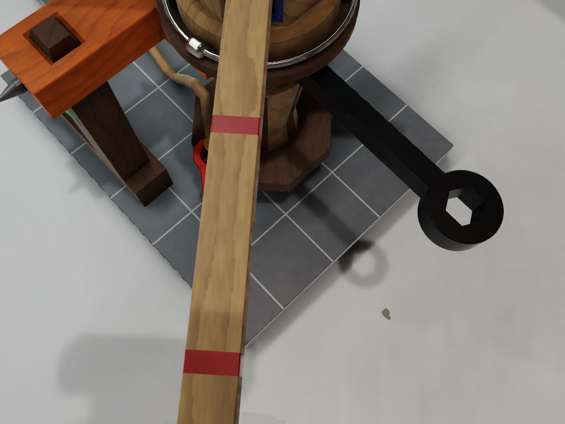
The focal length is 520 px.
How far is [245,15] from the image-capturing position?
11.5 cm

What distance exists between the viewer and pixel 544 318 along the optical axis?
0.249 metres

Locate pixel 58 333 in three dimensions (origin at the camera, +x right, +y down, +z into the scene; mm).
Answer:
(-105, 57, 242)

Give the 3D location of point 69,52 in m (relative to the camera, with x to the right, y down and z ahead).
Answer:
(-0.065, -0.049, 0.158)

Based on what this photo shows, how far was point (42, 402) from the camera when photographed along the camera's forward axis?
0.232 metres

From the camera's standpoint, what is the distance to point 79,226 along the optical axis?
10.20 inches

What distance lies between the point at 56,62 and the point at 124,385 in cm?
14.7

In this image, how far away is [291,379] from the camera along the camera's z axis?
23.8 cm

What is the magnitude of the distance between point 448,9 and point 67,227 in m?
0.246

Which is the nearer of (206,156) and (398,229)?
(206,156)

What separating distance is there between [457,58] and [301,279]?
0.521 ft

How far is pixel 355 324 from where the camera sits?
246mm

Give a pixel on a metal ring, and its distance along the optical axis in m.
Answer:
(313,52), 0.148 m

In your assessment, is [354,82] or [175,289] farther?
[354,82]

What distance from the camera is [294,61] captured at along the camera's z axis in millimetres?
147

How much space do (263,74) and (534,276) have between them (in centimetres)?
20.3

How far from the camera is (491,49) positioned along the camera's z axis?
11.72 inches

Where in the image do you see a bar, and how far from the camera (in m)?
(213, 319), 0.094 m
